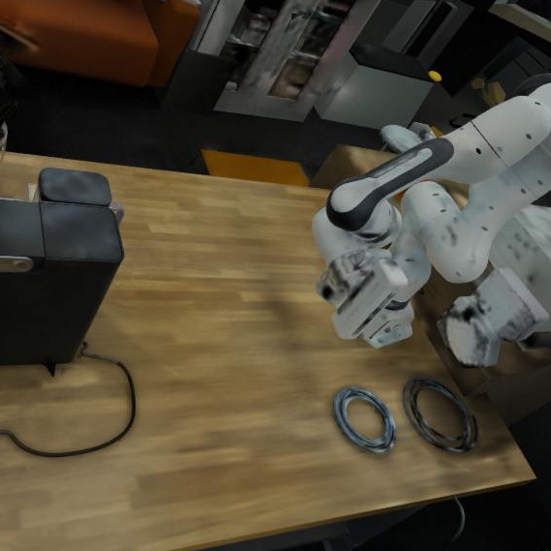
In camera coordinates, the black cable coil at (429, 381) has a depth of 1.56 m.
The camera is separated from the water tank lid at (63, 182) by 0.97 m.
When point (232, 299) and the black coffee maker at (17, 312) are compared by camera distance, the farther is point (232, 299).
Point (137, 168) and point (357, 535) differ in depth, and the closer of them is point (137, 168).
